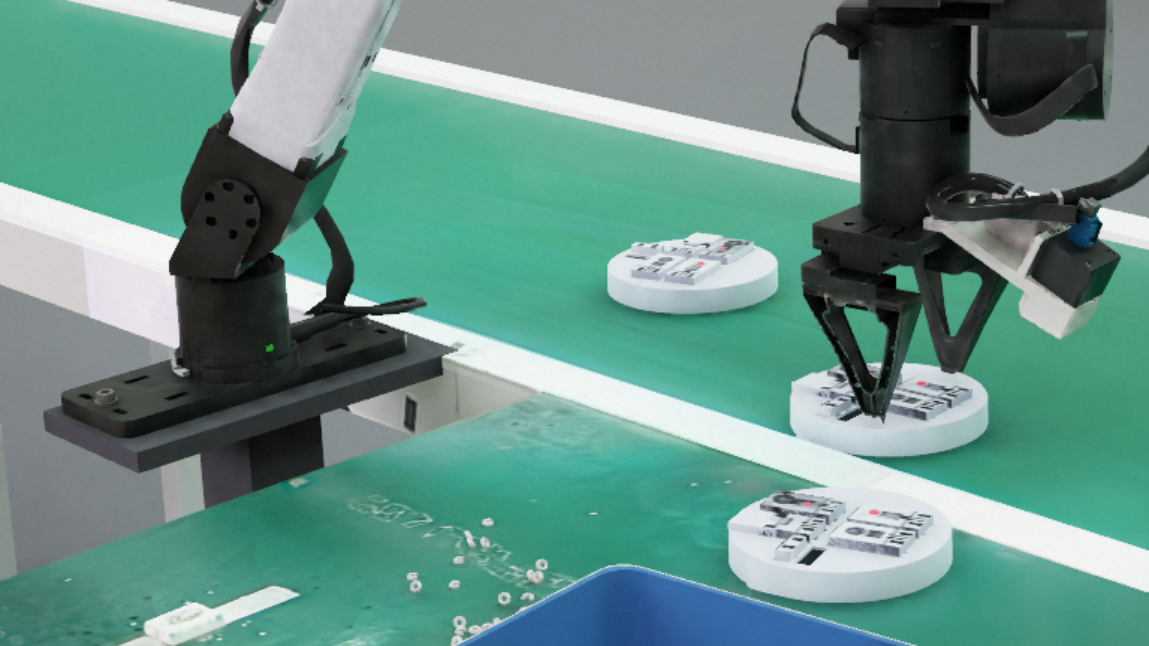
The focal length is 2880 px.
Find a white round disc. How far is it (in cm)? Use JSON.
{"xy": [905, 549], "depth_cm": 133.6}
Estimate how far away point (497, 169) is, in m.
2.071
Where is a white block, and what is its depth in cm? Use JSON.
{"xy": [196, 622], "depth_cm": 131.4}
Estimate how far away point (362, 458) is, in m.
1.521
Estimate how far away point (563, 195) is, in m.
2.002
